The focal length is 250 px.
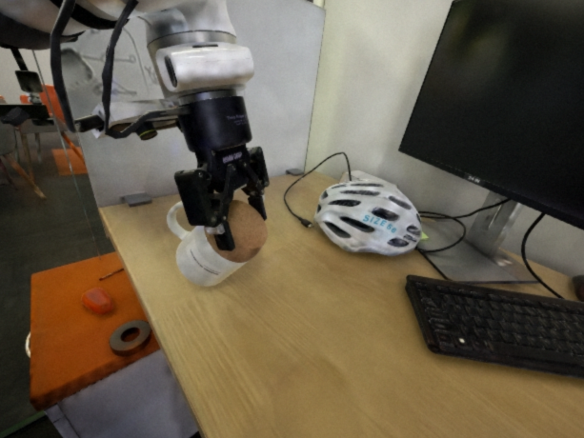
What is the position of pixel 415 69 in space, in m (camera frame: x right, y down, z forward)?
(0.371, -0.446, 0.732)

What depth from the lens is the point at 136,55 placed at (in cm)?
54.4

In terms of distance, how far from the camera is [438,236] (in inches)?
24.44

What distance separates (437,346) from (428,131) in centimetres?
50.5

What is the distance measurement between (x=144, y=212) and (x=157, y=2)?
1.664 feet

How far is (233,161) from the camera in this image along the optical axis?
297mm

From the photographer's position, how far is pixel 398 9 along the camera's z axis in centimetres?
72.7

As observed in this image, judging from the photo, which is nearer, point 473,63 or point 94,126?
point 94,126

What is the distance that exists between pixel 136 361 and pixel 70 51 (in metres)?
0.638

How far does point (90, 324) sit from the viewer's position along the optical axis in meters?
0.565

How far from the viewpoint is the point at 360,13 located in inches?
32.01

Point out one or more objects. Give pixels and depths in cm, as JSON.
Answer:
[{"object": "white bike helmet", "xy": [372, 216], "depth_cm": 49.0}, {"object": "black keyboard", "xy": [539, 341], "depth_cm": 34.7}, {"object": "white cup", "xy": [192, 258], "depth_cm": 33.5}]

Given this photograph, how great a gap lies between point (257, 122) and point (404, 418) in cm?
79.9

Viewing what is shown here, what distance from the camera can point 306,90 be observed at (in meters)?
0.891

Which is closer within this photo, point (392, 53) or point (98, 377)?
point (98, 377)

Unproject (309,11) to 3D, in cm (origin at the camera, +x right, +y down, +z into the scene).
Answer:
(5.5, -64.8, 77.1)

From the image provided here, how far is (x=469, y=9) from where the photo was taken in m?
0.523

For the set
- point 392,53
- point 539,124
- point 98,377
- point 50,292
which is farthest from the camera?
point 392,53
